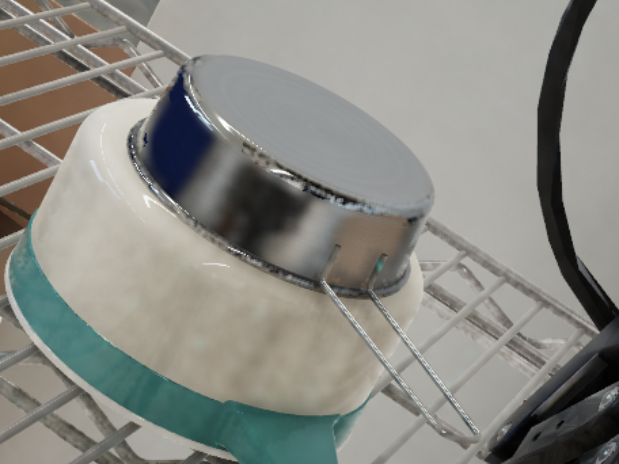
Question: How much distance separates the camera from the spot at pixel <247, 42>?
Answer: The range from the camera to the spot at pixel <247, 42> is 1547 mm.

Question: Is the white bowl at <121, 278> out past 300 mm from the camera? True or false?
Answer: True

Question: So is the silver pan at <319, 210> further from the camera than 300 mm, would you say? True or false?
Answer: True

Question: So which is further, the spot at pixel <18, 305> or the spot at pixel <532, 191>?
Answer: Comparing the spot at pixel <18, 305> with the spot at pixel <532, 191>, the object at greater depth is the spot at pixel <532, 191>.

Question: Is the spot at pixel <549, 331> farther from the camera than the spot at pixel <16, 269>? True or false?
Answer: True

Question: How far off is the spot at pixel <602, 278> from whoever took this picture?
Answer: The distance between the lens and the spot at pixel <602, 278> is 1483 mm.

